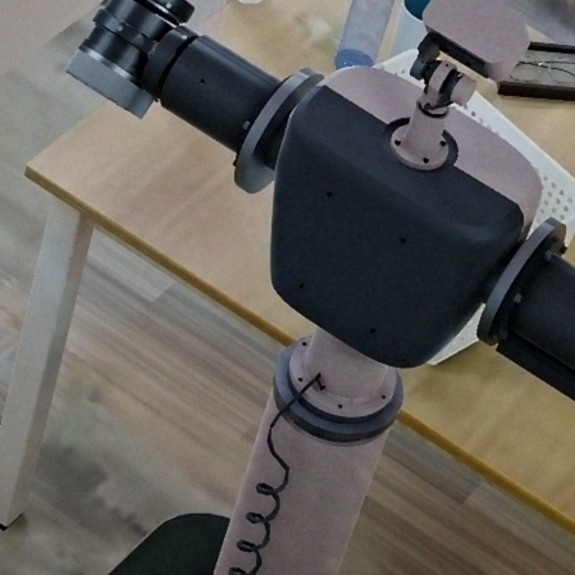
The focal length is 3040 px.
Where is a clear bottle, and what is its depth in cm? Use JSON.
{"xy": [356, 27], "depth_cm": 433.9}
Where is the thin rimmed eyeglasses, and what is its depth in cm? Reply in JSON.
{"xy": [528, 63], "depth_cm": 449.3}
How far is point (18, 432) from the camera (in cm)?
447.6
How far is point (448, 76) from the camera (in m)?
3.431
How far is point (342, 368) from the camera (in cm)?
370.5
